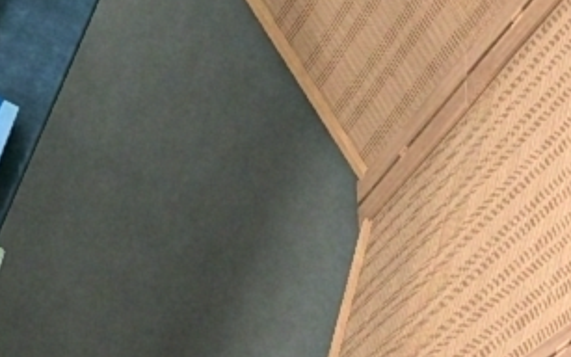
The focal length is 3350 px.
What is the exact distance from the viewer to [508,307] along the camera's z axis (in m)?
3.00

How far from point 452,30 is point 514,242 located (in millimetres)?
575

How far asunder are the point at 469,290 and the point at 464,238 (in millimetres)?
137

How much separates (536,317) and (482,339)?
9.50 inches

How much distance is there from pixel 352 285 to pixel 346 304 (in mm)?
25

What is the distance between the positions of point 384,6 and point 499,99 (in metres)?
0.40

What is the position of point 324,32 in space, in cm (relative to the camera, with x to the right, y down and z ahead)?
(4.7, -17.5, 402.7)

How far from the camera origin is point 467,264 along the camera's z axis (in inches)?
130.20

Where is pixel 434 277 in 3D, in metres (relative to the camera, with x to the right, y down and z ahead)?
(0.155, 0.104, 3.503)

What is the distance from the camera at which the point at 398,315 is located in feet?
12.09

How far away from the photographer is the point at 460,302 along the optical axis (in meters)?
3.29

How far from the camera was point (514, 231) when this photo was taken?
308.9 cm

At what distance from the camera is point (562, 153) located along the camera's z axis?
2.96m

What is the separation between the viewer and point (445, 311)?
336.4cm

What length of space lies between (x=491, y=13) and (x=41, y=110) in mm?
474

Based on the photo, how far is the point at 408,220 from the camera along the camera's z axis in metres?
3.83

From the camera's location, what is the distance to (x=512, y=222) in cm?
311.7

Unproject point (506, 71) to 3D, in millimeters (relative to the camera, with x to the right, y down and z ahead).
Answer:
(224, -108, 3410)
